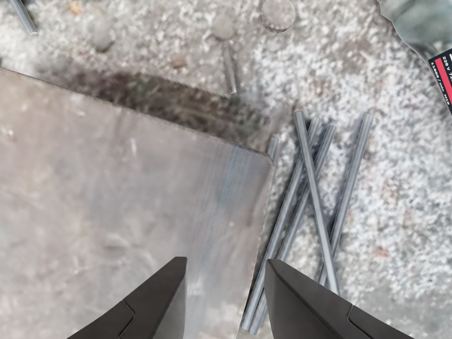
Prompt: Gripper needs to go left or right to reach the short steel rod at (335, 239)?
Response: Right.

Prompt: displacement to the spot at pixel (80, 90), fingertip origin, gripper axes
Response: Left by 8.8 centimeters, then up by 5.7 centimeters, then forward by 13.3 centimeters.

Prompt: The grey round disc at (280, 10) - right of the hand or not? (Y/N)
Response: Y.

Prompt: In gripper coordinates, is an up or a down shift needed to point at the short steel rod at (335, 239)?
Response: Down.

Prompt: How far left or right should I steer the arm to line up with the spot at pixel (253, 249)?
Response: Right by 1.7 centimeters.

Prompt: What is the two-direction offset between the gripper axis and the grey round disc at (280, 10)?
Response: Right by 4.6 centimeters, then up by 10.9 centimeters.

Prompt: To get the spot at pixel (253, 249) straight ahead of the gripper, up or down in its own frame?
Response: Down.

